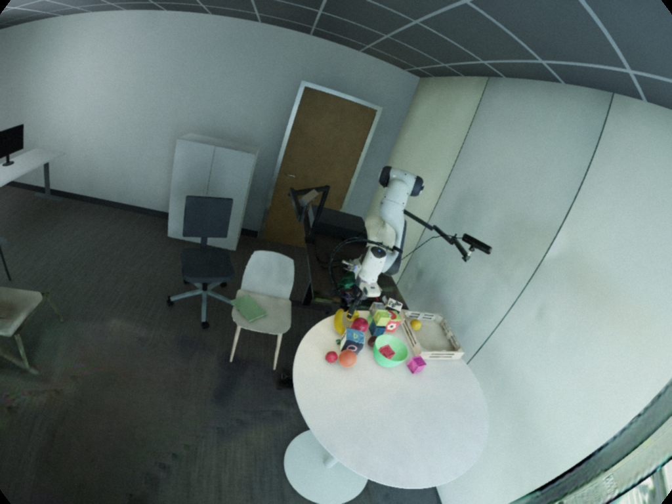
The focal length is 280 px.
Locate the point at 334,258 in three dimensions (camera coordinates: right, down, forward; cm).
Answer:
(-1.1, 4.5, 185.4)

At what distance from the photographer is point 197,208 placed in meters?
2.175

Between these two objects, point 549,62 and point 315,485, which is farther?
point 315,485

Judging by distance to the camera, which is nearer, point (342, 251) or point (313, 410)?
point (313, 410)

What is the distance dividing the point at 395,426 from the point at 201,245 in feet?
7.336

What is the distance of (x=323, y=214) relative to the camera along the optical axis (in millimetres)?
2253

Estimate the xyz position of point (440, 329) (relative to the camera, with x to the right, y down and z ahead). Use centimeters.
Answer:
(59.0, 43.4, 148.5)

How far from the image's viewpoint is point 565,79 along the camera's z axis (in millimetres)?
1093

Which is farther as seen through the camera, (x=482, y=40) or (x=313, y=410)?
(x=482, y=40)

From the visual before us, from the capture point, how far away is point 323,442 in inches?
29.54

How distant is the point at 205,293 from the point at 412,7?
8.944ft

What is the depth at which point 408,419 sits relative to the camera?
91.2cm

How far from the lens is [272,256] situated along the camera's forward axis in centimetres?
214.1

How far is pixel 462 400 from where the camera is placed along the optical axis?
1.056 meters

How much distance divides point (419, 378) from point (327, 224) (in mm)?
1332

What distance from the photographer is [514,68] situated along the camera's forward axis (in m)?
1.410

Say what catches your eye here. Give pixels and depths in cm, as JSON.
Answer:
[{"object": "picture cube", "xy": [349, 336], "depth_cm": 111.2}, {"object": "box", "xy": [436, 344], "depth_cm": 135.5}, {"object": "green folder", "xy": [243, 304], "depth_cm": 203.9}, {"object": "swivel chair", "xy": [196, 223], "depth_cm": 224.5}, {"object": "green bowl", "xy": [381, 339], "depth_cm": 118.6}, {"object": "white chair", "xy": [258, 283], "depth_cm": 220.0}]

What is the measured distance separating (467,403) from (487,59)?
218.3 cm
